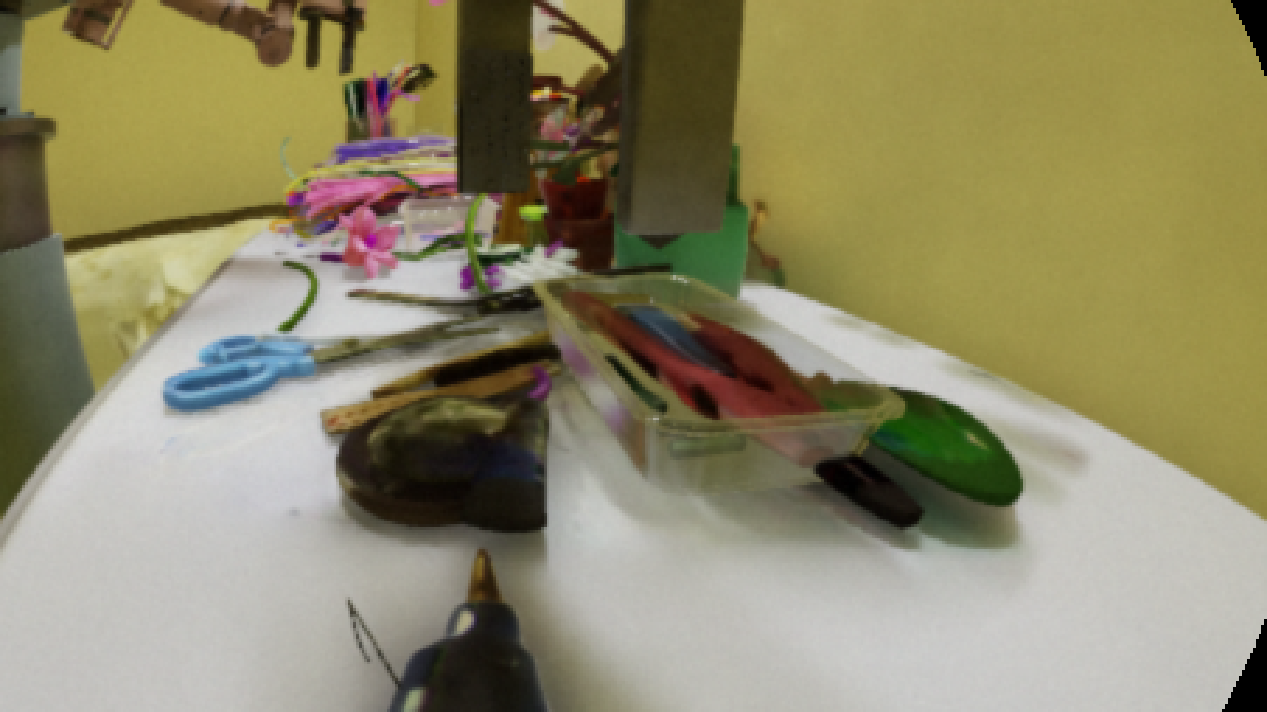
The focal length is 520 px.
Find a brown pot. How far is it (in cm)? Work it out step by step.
Position in the image: (578, 206)
Edges: (544, 199), (607, 199)
Apparent size = 607 - 544 = 63 px
Real size ≈ 5.9 cm
Distance = focal length · real size / apparent size = 520 · 5.9 / 63 = 48.7 cm
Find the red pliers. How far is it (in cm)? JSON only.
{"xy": [758, 363], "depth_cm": 22.1}
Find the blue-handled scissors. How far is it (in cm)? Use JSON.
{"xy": [273, 360], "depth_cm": 25.4}
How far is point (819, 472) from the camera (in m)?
0.172
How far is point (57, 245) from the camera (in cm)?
32.5
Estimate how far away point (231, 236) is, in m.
1.045
